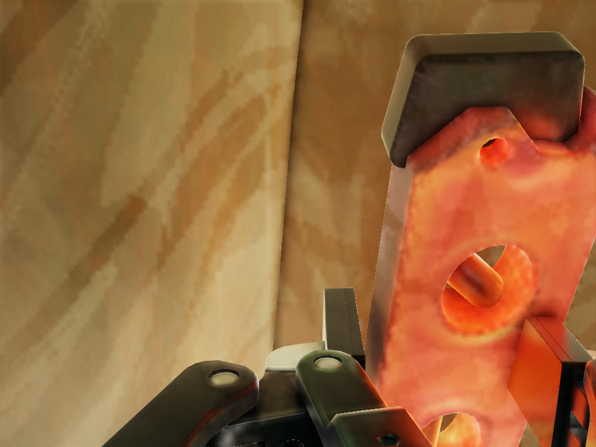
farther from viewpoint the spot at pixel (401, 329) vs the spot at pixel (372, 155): spot at pixel (372, 155)
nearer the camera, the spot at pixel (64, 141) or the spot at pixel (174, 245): spot at pixel (64, 141)
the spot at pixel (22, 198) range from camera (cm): 10.4
